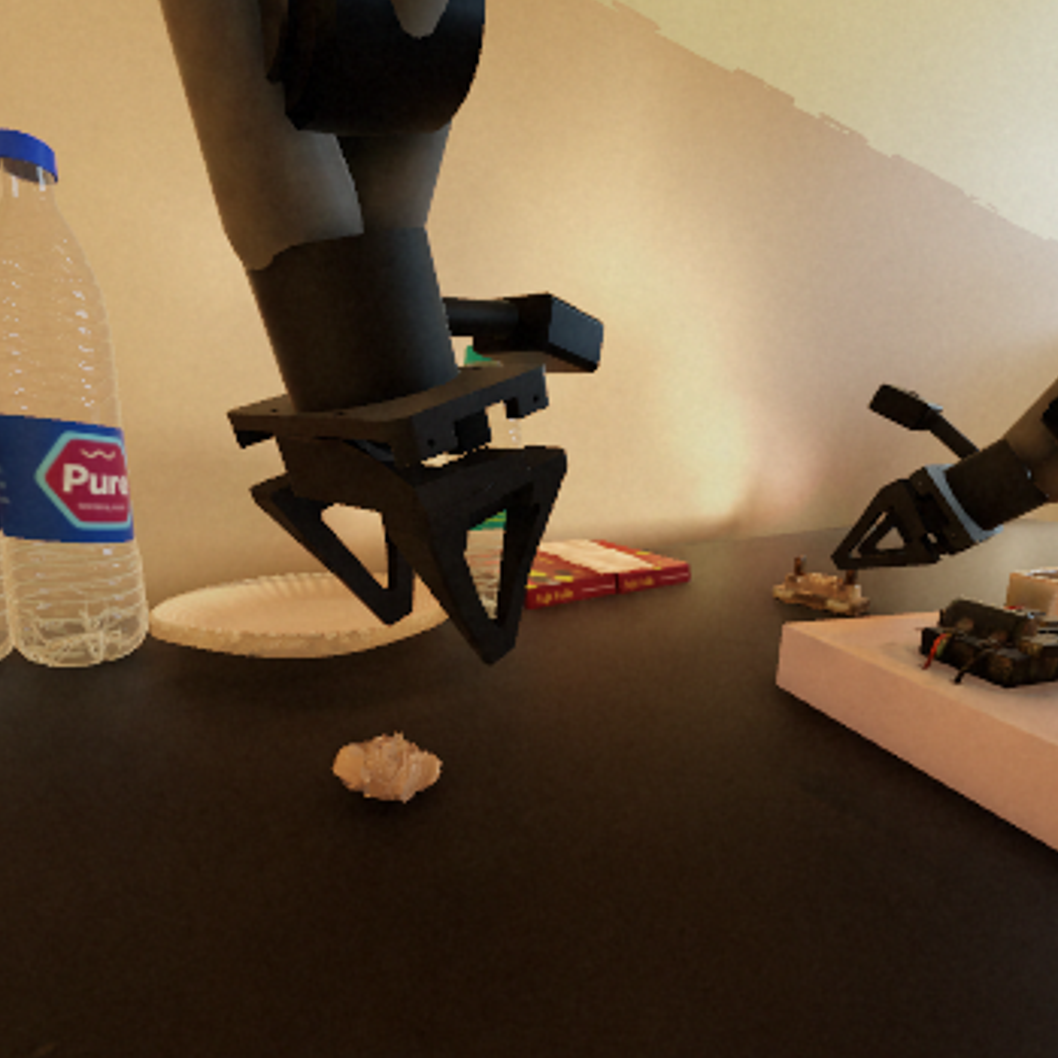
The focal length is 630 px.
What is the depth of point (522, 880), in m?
0.21
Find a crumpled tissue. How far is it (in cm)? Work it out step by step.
Position in the image: (398, 768)
Edge pixels: (345, 745), (427, 786)
Size in the image = sqrt((427 - 345)^2 + (786 - 745)^2) = 92 px
Actual size: about 3.7 cm
Depth = focal length * actual size / size in the image = 630 * 3.7 / 92 = 25.3 cm
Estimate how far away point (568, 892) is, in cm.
20.7
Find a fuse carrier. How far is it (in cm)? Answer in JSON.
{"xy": [816, 583], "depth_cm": 57.4}
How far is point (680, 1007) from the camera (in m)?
0.17
